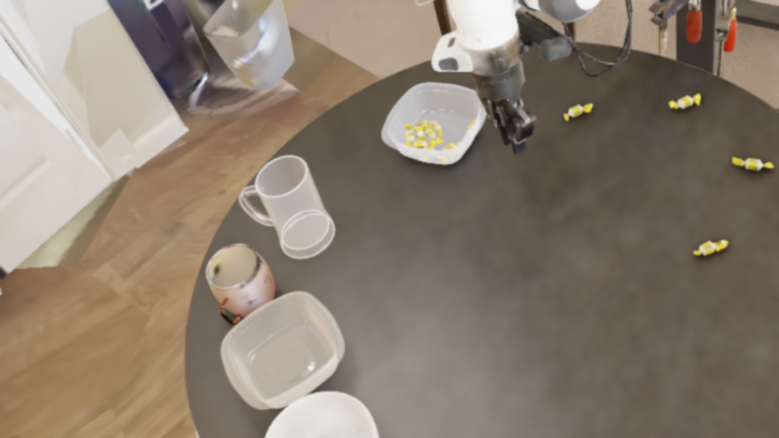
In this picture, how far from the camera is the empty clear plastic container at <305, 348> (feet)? 4.2
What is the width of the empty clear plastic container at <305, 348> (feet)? 0.6
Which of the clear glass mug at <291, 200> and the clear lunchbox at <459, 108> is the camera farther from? clear lunchbox
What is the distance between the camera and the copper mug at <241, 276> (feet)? 4.5
